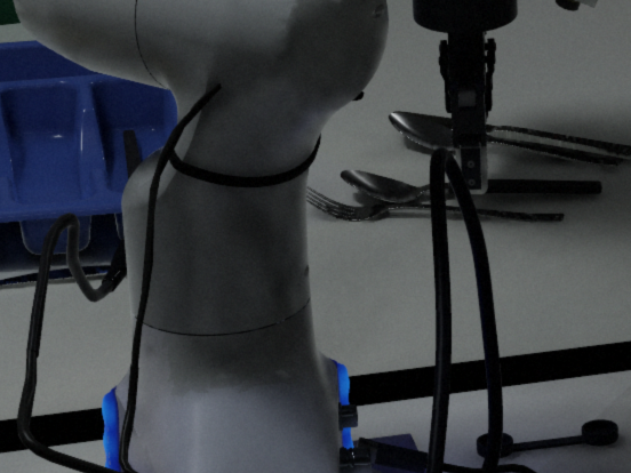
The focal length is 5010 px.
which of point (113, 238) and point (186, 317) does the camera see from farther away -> point (113, 238)
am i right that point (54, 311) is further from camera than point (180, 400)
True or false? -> true
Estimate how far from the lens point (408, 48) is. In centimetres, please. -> 393 centimeters
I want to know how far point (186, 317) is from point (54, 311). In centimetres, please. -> 51 centimeters
